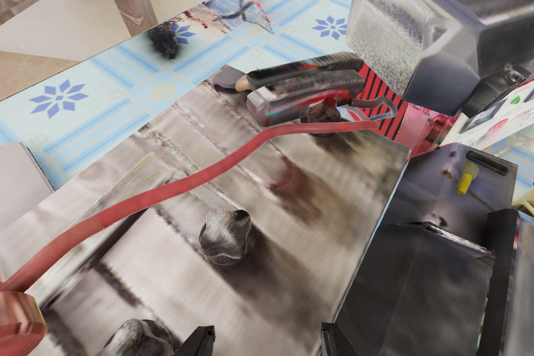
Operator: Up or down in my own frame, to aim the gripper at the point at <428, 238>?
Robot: Down
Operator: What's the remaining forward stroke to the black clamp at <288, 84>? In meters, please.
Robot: 0.090m
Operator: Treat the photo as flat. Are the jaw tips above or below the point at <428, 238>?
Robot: Below
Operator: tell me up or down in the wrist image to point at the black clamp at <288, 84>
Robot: Up
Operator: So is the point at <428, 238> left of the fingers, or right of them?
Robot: Right
